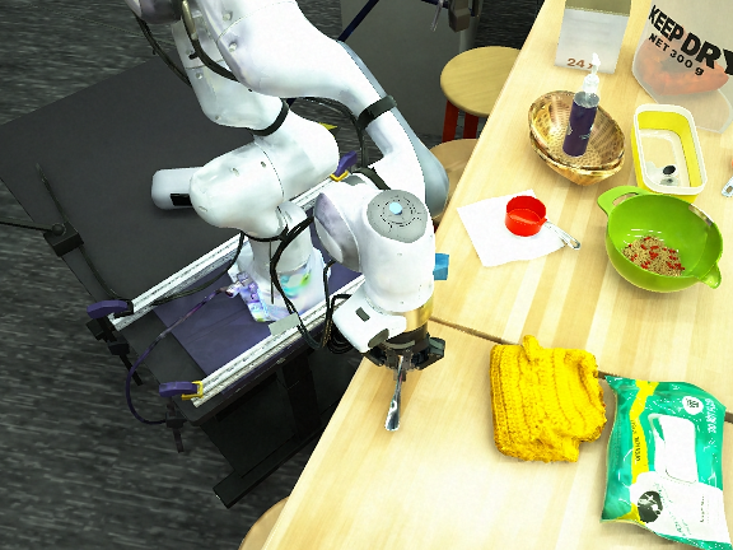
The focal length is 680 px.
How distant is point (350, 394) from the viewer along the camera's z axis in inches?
41.08

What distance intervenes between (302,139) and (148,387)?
1383mm

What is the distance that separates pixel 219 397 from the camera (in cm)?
127.3

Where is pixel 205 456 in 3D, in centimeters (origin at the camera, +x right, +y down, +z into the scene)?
(-47.5, 53.8, 203.7)

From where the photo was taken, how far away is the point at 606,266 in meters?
1.169

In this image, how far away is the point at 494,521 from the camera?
0.911m

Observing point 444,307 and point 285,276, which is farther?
point 285,276

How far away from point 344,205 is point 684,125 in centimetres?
87.5

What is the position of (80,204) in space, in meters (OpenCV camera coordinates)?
(-0.651, -0.161, 1.589)

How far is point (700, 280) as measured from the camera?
3.407ft

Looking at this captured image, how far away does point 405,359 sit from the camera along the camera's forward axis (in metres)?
0.958

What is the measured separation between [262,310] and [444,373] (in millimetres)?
448

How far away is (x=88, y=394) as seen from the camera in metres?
2.191

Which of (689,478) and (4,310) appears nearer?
(689,478)

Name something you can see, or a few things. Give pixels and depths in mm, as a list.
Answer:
- brown wicker basket [602, 157]: 1300 mm
- green bowl [686, 237]: 1159 mm
- white napkin [488, 228]: 1233 mm
- yellow cloth [526, 386]: 984 mm

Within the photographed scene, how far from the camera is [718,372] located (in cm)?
103.1

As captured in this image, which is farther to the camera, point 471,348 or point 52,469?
point 52,469

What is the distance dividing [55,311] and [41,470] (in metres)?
0.584
